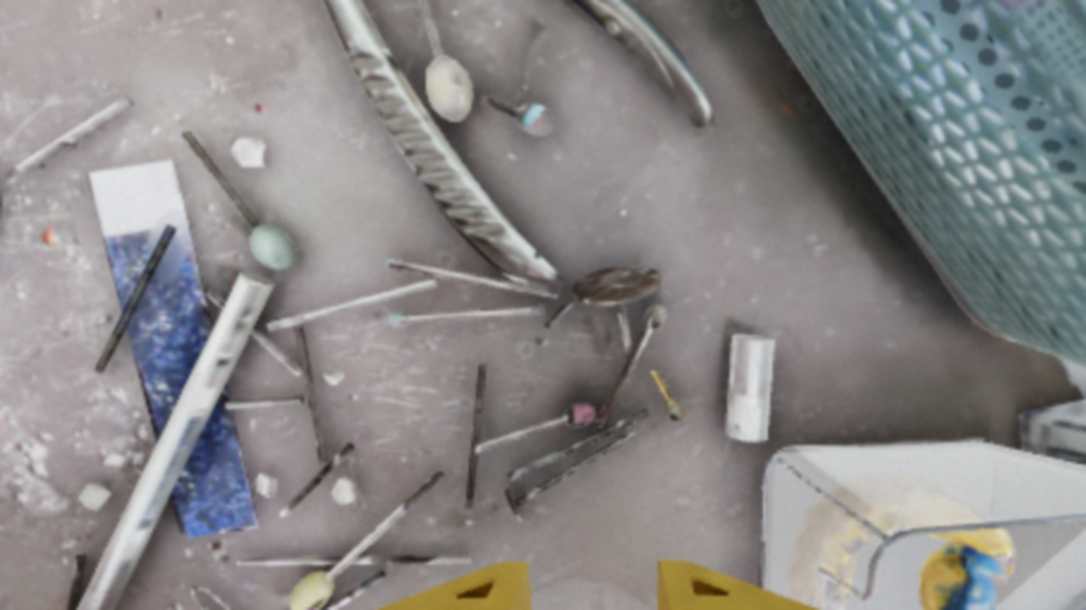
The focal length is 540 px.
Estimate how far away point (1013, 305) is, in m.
0.127
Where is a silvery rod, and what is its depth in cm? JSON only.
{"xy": [221, 367], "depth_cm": 14.1}
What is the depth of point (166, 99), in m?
0.142
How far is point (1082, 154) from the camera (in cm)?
8.6
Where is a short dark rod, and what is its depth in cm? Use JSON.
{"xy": [147, 276], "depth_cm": 14.3}
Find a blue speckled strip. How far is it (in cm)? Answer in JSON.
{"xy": [171, 324], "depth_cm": 14.7}
